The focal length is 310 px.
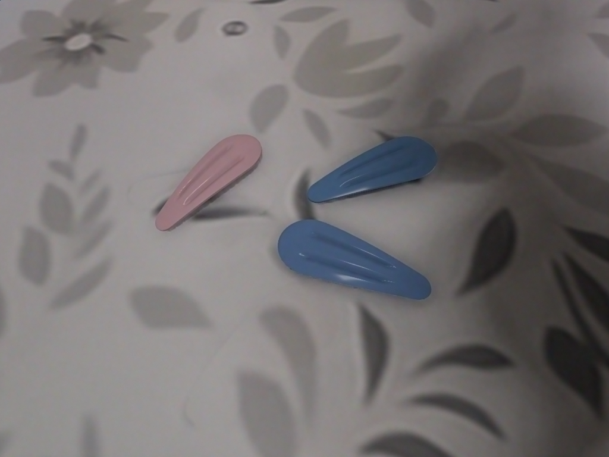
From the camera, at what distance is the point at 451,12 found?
5.10 inches

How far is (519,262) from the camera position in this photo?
8.9 cm

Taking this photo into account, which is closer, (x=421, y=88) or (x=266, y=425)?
(x=266, y=425)

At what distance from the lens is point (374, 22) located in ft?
0.429

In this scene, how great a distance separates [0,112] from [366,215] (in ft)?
0.502

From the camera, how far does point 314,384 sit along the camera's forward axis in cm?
8.1

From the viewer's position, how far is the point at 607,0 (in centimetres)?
12.6

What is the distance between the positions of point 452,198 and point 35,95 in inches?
6.62

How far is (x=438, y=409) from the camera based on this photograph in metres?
0.077

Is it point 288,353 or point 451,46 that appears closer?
point 288,353

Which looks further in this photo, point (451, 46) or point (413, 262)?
point (451, 46)

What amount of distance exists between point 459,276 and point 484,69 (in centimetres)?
8.2

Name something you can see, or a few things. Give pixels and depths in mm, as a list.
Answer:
- blue hair clip (353, 261): 88 mm
- pink hair clip (216, 172): 103 mm

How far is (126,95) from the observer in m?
0.126

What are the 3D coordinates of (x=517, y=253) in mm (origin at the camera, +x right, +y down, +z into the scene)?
(61, 7, 90)

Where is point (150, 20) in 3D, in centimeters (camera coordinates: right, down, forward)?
(-7.1, -9.5, 14.3)

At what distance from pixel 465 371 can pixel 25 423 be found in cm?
11.7

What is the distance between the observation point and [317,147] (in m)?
0.109
